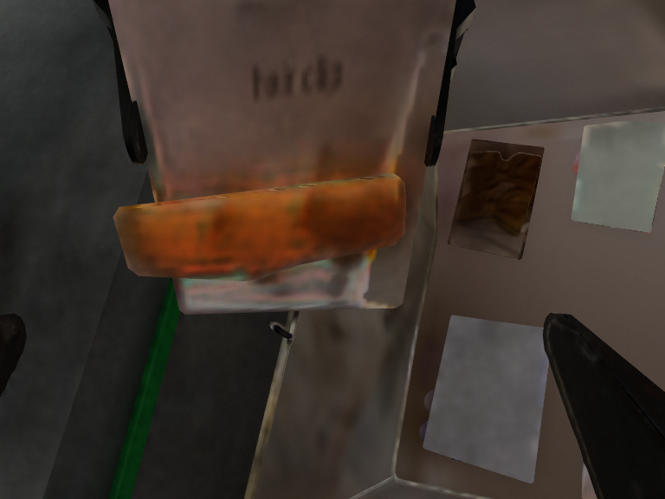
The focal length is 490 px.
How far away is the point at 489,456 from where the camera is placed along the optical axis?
33.9cm

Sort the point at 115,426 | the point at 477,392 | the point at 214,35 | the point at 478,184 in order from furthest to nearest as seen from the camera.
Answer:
the point at 478,184 > the point at 477,392 > the point at 115,426 > the point at 214,35

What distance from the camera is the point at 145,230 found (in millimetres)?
107

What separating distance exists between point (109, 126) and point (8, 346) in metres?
0.192

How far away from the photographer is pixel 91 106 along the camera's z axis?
251 mm

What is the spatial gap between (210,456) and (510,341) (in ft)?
0.731

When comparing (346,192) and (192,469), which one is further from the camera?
(192,469)

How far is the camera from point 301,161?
0.339ft

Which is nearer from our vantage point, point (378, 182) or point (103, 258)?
point (378, 182)

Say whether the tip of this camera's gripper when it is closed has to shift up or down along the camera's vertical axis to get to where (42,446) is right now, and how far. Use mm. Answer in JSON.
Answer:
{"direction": "down", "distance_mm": 72}

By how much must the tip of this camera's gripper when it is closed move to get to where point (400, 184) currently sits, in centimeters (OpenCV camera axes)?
(2.2, -2.1, 1.0)

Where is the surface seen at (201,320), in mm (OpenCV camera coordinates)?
(-69, 37, 259)

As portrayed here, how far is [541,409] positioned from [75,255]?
0.303m

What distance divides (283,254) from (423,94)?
45 mm

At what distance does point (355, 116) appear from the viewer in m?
0.097

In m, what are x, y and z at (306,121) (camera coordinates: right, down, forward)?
(-0.005, -0.025, 0.098)

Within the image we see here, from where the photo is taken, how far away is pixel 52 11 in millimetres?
305

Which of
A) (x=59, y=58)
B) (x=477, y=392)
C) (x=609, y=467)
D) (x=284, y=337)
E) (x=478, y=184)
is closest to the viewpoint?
(x=609, y=467)

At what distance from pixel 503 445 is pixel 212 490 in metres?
0.196

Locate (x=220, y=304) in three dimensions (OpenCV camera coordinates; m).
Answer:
(-0.029, 0.014, 0.128)

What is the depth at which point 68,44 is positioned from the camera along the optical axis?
0.921 feet

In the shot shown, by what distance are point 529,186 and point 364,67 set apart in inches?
13.40

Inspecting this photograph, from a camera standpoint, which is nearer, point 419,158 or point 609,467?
point 609,467

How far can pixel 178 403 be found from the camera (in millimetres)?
245

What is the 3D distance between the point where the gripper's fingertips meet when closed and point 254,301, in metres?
0.039

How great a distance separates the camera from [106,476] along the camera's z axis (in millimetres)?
212

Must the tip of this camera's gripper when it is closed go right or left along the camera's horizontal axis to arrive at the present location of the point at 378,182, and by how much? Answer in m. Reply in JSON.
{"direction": "right", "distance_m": 0.018}
